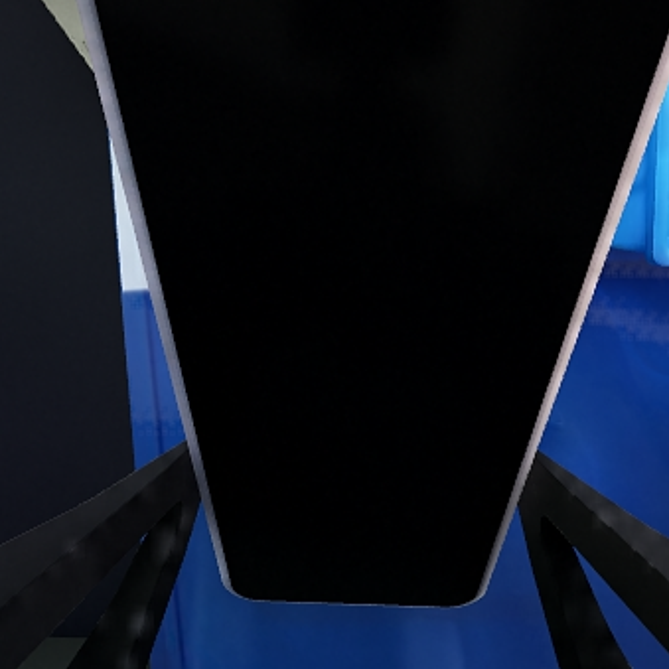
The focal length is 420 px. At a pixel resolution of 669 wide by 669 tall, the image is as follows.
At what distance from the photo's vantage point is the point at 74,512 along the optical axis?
0.249ft

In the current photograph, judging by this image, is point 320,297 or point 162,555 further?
point 162,555

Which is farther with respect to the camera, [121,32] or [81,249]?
[81,249]

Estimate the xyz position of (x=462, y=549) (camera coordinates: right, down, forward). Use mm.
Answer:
(35, 55, 117)

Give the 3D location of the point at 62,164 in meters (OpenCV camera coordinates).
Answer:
(-0.604, -0.396, 0.924)

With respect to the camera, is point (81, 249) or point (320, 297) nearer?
point (320, 297)

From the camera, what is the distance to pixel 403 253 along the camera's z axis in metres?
0.066

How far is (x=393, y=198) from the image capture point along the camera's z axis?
0.199ft

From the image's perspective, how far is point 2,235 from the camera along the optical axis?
974 mm

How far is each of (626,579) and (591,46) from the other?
0.077 m

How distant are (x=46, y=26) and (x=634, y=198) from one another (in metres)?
1.195

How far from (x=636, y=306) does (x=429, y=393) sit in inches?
6.68

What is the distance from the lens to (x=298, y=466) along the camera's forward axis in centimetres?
10.0

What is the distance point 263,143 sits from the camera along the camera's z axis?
0.057 meters

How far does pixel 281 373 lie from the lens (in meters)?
0.084

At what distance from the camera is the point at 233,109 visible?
0.055m

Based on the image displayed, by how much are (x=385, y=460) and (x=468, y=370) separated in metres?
0.031
